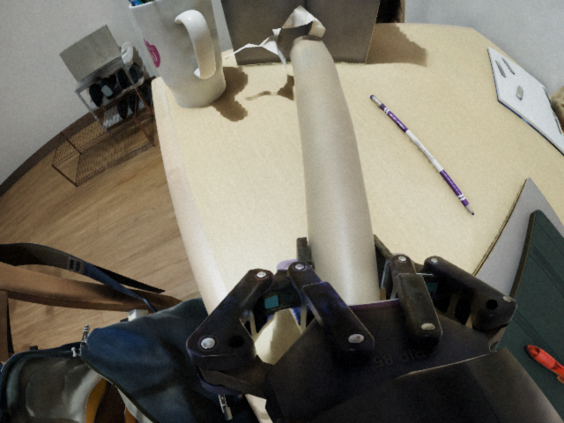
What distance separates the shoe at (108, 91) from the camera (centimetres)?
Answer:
about 111.3 centimetres
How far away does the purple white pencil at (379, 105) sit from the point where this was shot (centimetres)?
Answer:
about 26.4 centimetres
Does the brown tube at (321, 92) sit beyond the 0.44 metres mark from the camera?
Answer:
no
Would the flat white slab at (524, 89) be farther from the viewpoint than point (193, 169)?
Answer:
yes
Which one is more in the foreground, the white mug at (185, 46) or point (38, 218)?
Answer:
the white mug at (185, 46)
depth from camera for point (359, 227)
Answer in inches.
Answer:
about 5.4 inches
